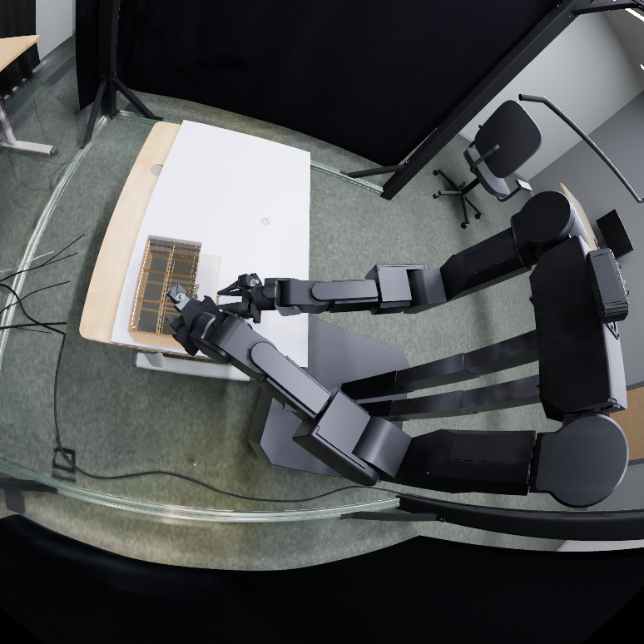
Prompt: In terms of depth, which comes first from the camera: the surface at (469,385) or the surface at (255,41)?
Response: the surface at (255,41)

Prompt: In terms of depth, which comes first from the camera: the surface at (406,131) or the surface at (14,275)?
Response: the surface at (14,275)

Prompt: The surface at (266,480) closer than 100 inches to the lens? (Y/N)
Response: Y

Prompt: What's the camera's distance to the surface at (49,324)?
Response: 37.3 inches

